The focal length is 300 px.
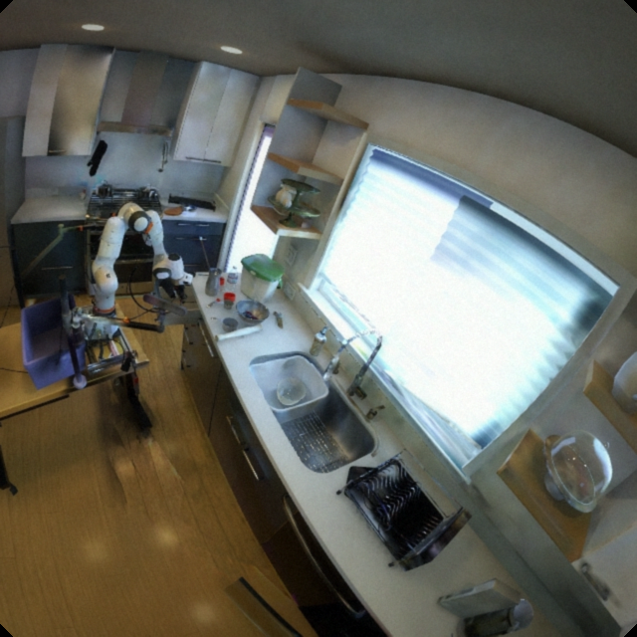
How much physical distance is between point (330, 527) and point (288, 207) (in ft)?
4.907

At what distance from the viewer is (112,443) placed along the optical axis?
1.594m

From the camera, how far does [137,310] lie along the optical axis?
269.7 centimetres

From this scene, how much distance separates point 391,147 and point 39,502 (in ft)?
9.178

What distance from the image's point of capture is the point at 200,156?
103.35 inches

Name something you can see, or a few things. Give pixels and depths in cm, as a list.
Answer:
- clear glass container (571, 445): 59.6 cm
- black dish rack (394, 490): 108.0 cm
- bin (263, 288): 181.6 cm
- cabinet door (263, 526): 129.8 cm

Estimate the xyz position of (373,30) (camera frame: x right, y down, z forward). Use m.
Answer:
(0.199, -1.038, 0.733)

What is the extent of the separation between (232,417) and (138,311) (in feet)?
6.412

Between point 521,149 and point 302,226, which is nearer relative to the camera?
point 521,149

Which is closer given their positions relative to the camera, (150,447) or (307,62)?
(307,62)

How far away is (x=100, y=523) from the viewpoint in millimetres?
1148

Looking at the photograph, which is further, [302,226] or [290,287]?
[290,287]

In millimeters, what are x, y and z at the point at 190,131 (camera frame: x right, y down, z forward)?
(-1244, -1815, 2391)

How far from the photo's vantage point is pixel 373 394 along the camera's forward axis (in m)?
1.499

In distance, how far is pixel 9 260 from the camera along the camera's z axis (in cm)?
167.5

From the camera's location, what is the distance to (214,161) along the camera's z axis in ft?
8.912

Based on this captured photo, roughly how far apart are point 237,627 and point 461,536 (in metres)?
1.268

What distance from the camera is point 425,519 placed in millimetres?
994
